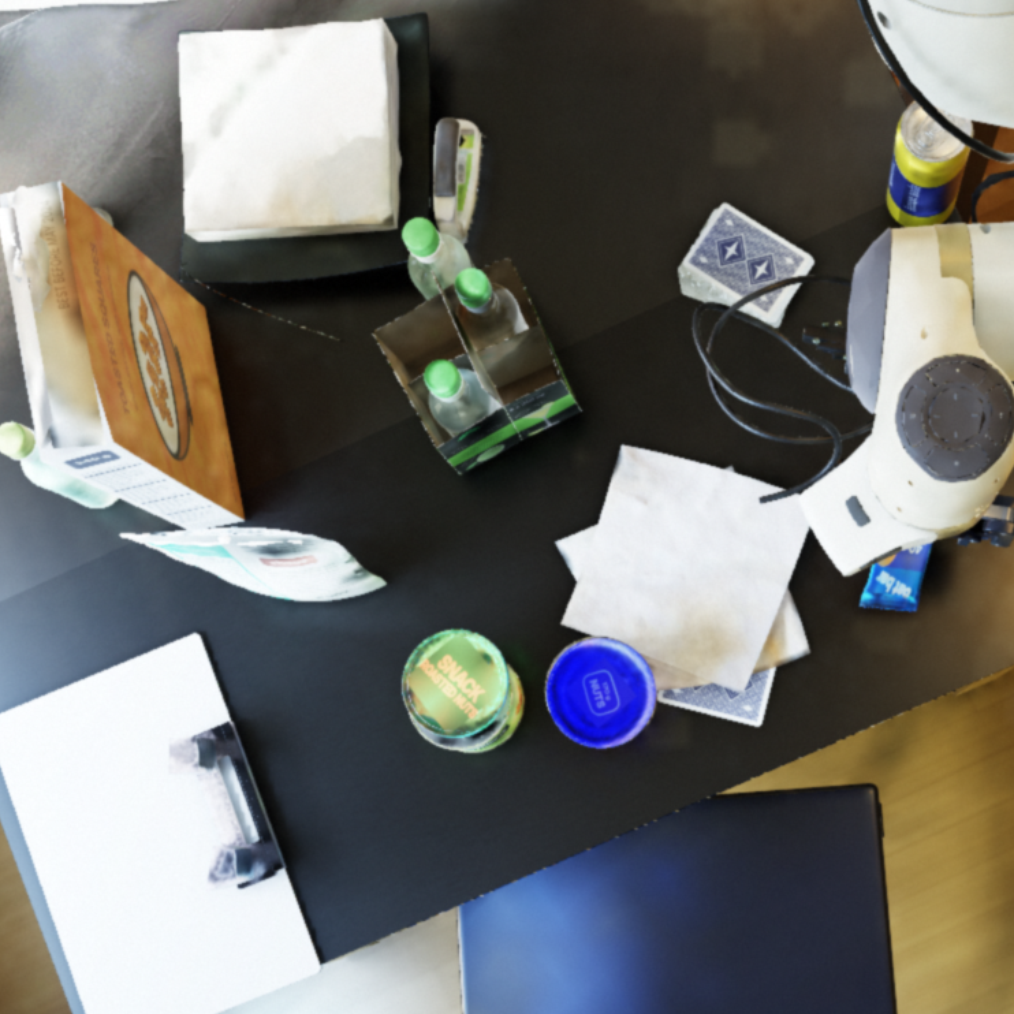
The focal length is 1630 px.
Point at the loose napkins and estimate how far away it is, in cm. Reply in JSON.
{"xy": [719, 585], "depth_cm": 132.9}
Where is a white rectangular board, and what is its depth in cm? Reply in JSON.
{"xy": [148, 903], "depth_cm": 135.5}
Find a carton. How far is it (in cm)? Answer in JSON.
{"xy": [135, 340], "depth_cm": 121.0}
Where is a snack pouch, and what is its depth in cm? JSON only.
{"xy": [253, 552], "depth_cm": 122.0}
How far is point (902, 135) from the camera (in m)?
1.210
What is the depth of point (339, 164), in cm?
131.5
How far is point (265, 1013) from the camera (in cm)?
208.8
